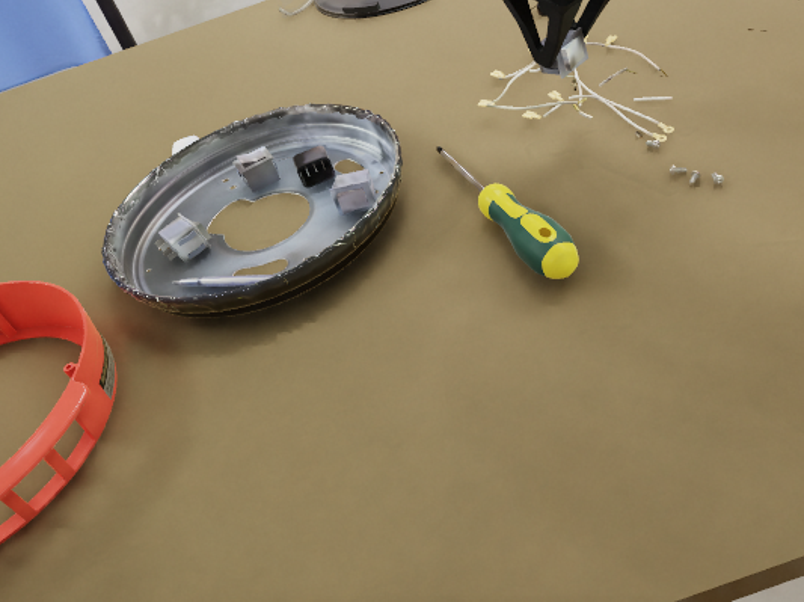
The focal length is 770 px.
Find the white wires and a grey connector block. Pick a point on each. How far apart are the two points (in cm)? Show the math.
White wires: at (665, 129), depth: about 56.9 cm
Grey connector block: at (575, 38), depth: about 54.6 cm
Gap in the image plane: about 9.2 cm
Depth gap = 56.9 - 54.6 = 2.3 cm
Distance = sqrt(gap in the image plane^2 + depth gap^2) = sqrt(9.2^2 + 2.3^2) = 9.5 cm
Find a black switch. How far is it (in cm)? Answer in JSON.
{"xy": [322, 171], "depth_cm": 64.2}
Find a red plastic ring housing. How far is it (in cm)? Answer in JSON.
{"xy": [50, 311], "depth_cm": 57.0}
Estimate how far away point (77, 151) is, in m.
0.799
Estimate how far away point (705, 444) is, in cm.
37.8
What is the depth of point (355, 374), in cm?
47.1
